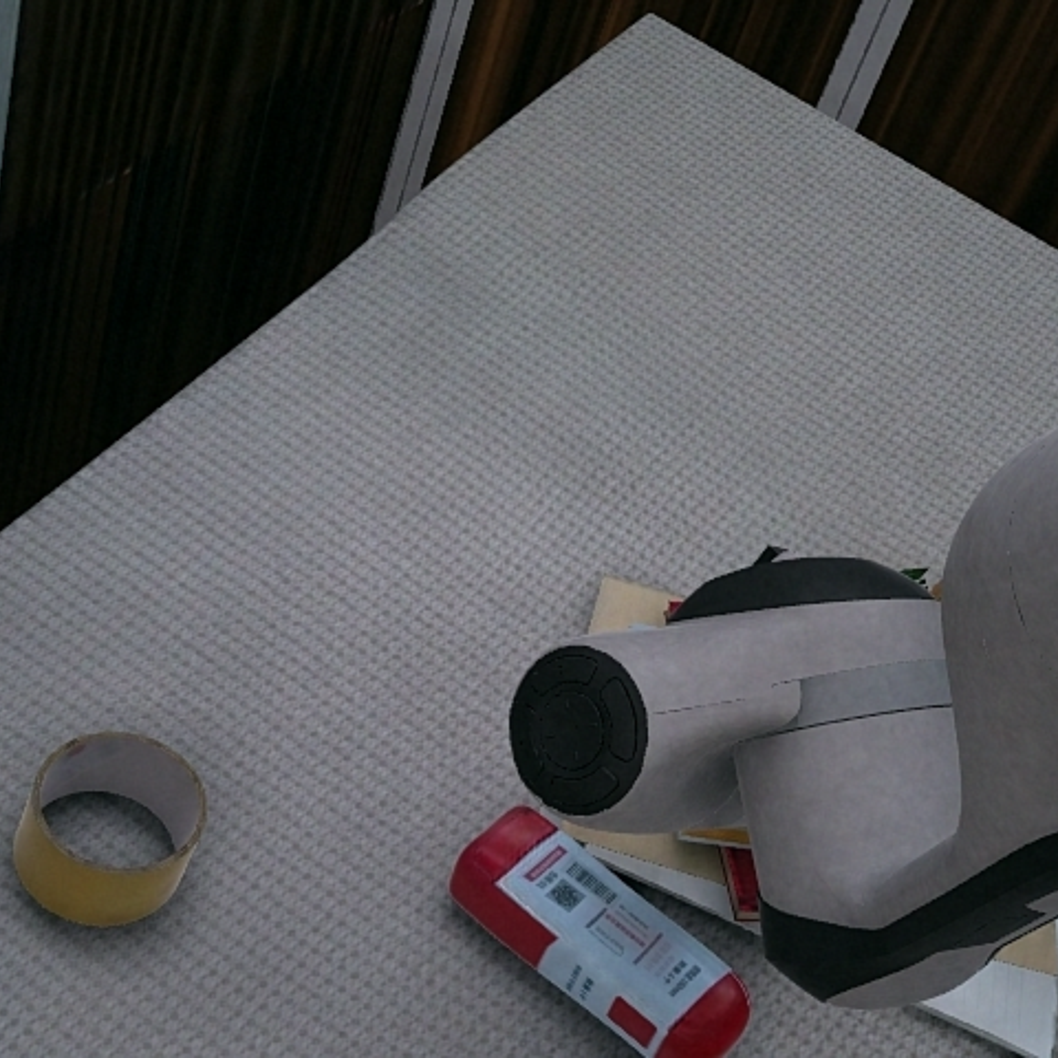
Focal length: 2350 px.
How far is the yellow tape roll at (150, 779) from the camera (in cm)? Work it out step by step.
True size ~ 9.5 cm
Edges: (70, 919), (147, 738)
Size in pixels = sqrt((147 - 70)**2 + (919 - 738)**2) = 197 px
Distance from the camera = focal length * true size / size in pixels = 2350 * 9.5 / 197 = 113.3 cm
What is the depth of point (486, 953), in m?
1.17
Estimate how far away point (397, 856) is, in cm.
120.1
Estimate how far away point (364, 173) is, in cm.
198.7
